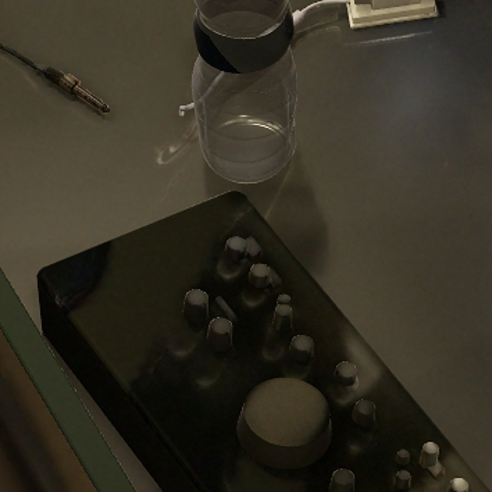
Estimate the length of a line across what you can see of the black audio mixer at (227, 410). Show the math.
Physical span ≈ 15.6 cm
Edge pixels: (150, 475), (344, 314)
Apparent span = sqrt((344 - 150)^2 + (475 - 314)^2) = 252 px
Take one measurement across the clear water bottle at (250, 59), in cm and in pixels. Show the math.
Physical span ≈ 6.1 cm
Edge pixels: (196, 61), (292, 58)
Apparent span = sqrt((292 - 196)^2 + (61 - 58)^2) = 96 px
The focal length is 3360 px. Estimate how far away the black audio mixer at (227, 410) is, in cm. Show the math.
Depth = focal length * physical span / apparent span = 3360 * 15.6 / 252 = 208.0 cm
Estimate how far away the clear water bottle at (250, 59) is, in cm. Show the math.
Depth = focal length * physical span / apparent span = 3360 * 6.1 / 96 = 213.5 cm
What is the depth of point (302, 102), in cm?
222.5
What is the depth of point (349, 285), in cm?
213.1
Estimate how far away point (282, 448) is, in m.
1.97
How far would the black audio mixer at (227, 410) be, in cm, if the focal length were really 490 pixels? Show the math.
Depth = focal length * physical span / apparent span = 490 * 15.6 / 252 = 30.3 cm
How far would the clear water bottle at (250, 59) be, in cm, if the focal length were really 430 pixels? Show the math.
Depth = focal length * physical span / apparent span = 430 * 6.1 / 96 = 27.3 cm
